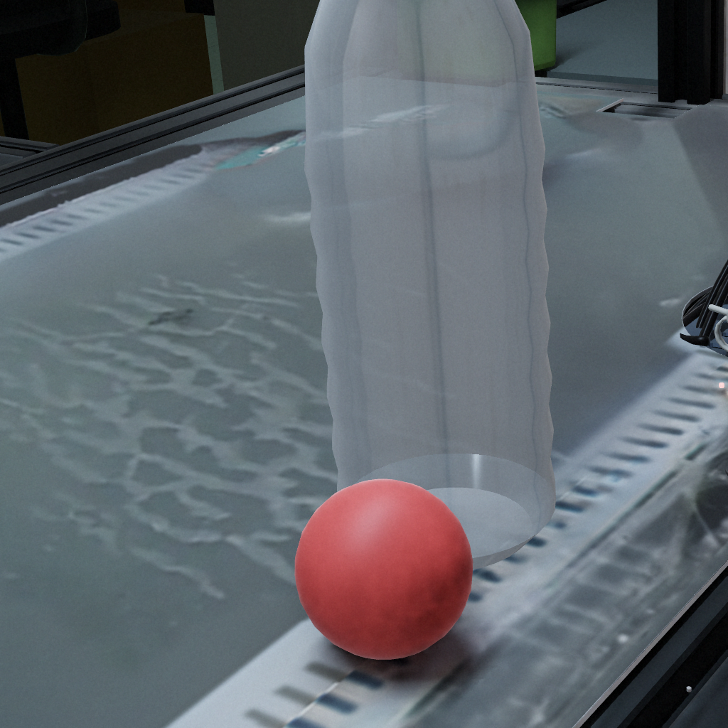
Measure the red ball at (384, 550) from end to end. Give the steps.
Physical span ≈ 4.3 cm
Edge pixels: (380, 659), (387, 479)
Span in the image = √((387 - 380)² + (659 - 479)²) = 180 px
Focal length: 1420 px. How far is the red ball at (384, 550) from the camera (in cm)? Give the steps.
Depth = focal length · physical span / span in the image = 1420 · 4.3 / 180 = 33.9 cm
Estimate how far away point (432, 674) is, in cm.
34.5
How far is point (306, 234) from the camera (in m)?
0.667
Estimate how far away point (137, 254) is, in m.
0.659
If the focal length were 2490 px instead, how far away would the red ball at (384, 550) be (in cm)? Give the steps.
Depth = focal length · physical span / span in the image = 2490 · 4.3 / 180 = 59.5 cm
